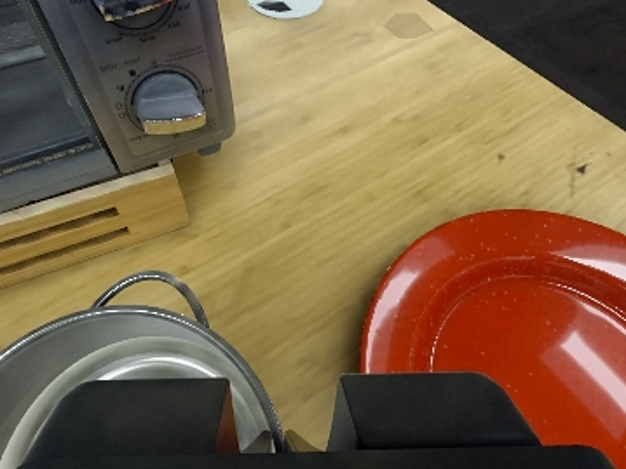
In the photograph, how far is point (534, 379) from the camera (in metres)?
0.28

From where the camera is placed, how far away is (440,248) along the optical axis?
298 mm

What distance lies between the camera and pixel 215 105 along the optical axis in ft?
0.79

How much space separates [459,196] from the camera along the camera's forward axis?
0.35 metres

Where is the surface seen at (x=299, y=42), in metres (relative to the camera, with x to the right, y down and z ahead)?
(-0.017, -0.210, 0.444)

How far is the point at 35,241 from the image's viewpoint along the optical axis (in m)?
0.25

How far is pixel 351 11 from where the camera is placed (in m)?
0.48

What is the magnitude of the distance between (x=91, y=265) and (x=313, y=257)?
0.16 m

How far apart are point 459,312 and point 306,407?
123 millimetres

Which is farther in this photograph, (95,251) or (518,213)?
(518,213)

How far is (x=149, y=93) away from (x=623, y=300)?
0.34m

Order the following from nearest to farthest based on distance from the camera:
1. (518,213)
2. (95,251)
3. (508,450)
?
(508,450), (95,251), (518,213)

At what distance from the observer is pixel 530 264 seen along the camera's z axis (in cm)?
31.0

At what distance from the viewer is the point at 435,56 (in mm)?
446

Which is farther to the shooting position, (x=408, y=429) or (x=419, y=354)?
(x=419, y=354)

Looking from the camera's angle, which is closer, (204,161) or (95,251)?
(95,251)

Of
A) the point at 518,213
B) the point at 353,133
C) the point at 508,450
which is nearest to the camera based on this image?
the point at 508,450

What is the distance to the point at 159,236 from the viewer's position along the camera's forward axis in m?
0.31

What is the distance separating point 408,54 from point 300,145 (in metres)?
0.18

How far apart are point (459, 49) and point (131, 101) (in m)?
0.38

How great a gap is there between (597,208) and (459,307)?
6.27 inches

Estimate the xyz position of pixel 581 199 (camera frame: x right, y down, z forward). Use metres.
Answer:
(0.219, -0.030, 0.359)

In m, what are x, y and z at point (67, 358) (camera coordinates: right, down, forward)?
(-0.104, 0.052, 0.166)
